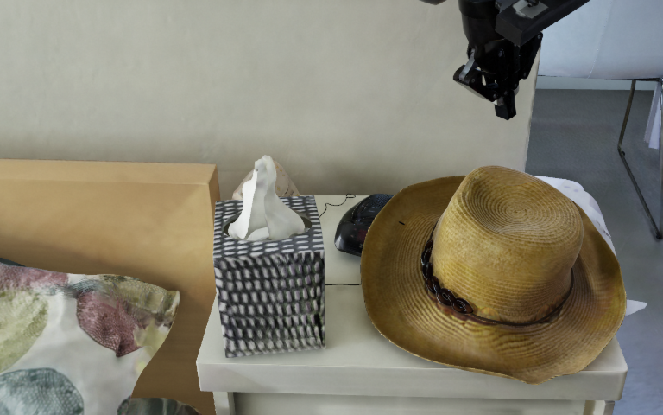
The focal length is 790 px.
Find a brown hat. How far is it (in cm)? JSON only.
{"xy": [528, 260], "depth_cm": 81.0}
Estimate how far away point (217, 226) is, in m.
0.83
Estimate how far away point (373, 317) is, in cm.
88.0
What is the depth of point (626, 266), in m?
2.09
